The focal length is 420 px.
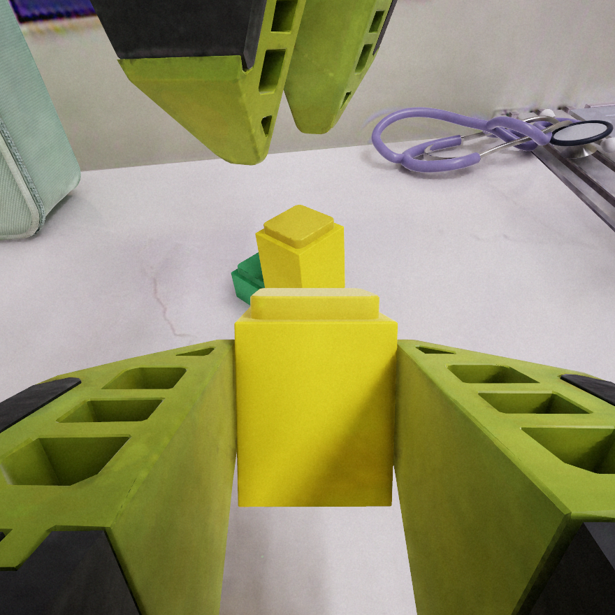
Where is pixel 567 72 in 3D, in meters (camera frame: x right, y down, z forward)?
(0.277, -0.250, 0.461)

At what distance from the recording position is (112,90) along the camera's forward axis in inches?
18.19

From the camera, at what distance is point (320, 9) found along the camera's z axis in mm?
149

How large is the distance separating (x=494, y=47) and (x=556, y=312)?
347 mm

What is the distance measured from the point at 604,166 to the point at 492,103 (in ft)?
0.54

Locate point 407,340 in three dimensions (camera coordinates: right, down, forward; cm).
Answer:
(2.1, 0.7, 8.6)

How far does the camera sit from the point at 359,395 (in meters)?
0.08

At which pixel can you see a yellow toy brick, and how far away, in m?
(305, 399), 0.083 m

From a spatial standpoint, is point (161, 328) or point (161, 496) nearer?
point (161, 496)

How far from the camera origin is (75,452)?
45 millimetres

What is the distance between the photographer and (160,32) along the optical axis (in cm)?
9.5

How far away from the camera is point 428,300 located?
25.0 cm

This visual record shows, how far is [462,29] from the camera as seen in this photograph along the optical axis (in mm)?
433

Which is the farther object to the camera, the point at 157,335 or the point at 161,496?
the point at 157,335

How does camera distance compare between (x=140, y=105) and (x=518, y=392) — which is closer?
(x=518, y=392)

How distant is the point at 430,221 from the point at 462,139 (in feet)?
0.47

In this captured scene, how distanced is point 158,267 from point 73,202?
0.540 ft

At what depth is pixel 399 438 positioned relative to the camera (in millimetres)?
81
